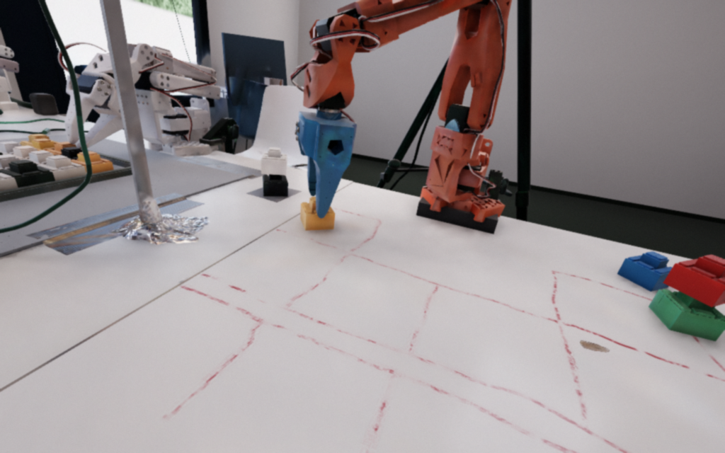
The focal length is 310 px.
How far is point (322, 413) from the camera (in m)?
0.16
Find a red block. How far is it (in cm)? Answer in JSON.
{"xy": [688, 274], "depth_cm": 24.6}
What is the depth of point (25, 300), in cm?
20.4
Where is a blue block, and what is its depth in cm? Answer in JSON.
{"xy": [649, 274], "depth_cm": 30.8}
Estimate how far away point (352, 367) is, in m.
0.18
